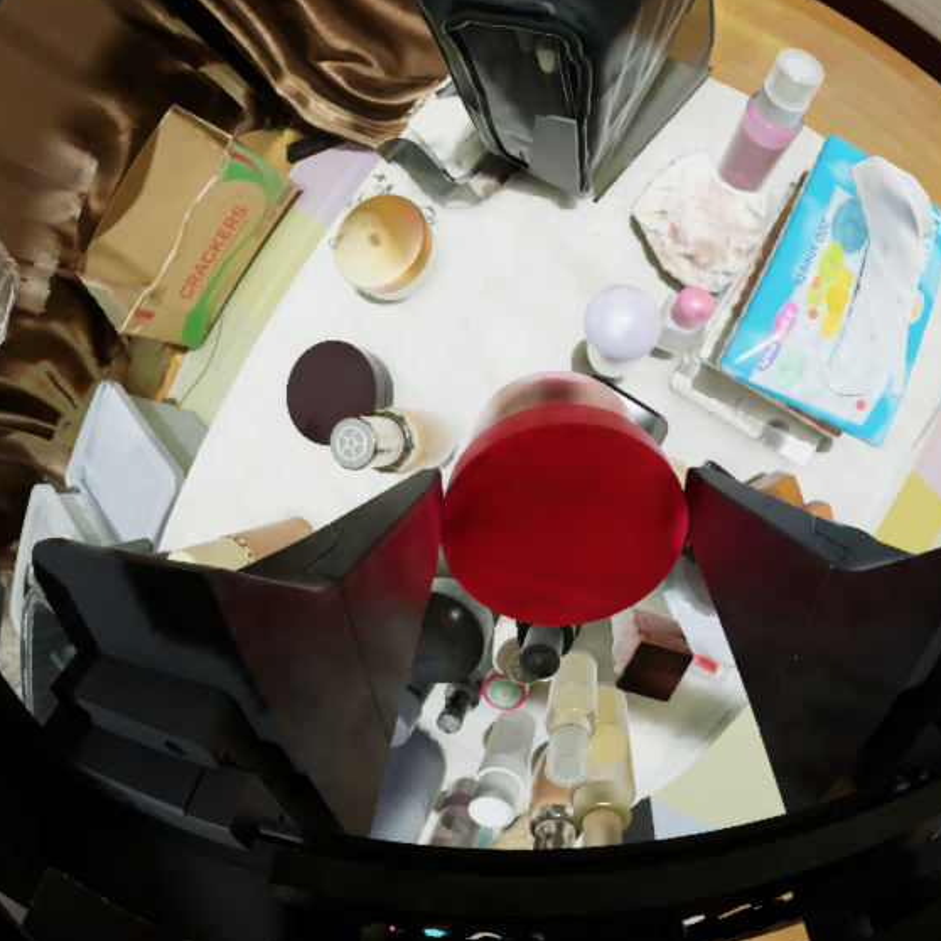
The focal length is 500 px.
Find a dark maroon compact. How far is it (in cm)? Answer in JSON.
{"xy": [328, 387], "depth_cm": 32.4}
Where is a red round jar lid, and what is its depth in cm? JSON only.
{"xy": [592, 516], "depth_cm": 10.3}
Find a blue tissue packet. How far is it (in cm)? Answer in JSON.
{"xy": [887, 235], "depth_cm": 21.6}
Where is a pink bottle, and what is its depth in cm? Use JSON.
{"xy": [751, 140], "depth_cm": 24.2}
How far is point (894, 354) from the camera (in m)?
0.238
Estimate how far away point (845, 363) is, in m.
0.243
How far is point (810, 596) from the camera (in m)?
0.061
